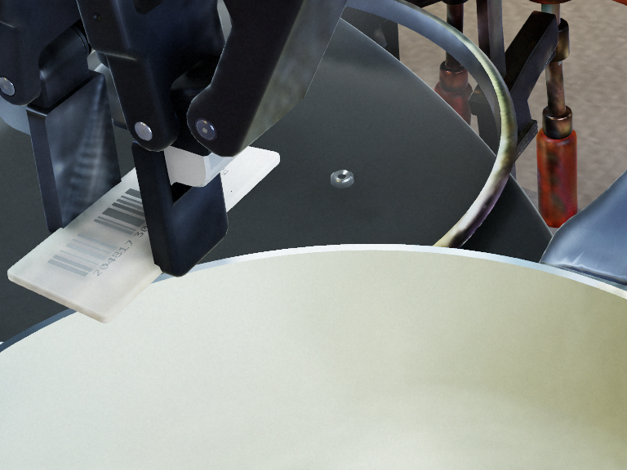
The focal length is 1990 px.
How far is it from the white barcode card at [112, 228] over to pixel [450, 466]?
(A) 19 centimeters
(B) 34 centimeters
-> (A)
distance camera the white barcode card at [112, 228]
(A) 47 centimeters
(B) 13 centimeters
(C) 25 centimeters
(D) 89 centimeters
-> (A)
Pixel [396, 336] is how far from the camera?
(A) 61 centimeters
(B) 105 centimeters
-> (A)
